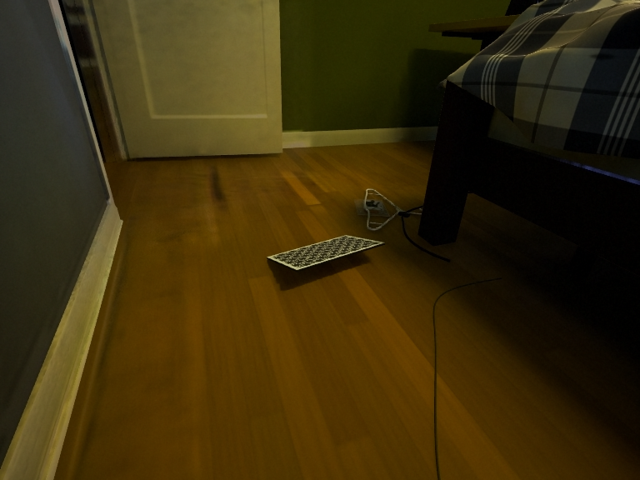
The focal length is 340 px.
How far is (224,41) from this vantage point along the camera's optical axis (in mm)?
1706

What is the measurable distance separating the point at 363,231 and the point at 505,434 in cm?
75.2

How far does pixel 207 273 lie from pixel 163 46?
132.5 cm

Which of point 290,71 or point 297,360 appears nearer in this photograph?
point 297,360

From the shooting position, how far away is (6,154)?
0.560 metres

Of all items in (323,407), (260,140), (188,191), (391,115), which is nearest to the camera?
(323,407)

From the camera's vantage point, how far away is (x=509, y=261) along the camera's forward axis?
3.491 feet

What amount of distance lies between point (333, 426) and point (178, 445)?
24.9 cm

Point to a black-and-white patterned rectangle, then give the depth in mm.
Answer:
(332, 247), 1029 mm

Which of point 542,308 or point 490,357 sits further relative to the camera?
point 542,308

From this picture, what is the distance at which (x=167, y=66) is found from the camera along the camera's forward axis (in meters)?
1.698

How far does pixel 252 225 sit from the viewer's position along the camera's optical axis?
4.034 ft

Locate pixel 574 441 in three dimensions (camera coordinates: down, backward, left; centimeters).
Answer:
(33.3, -56.5, -42.1)

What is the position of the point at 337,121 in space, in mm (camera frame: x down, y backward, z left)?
(-793, -2280, -120)

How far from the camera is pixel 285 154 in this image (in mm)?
2095

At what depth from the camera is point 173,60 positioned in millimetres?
1693

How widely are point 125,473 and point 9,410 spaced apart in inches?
7.08

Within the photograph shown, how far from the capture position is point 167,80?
67.98 inches
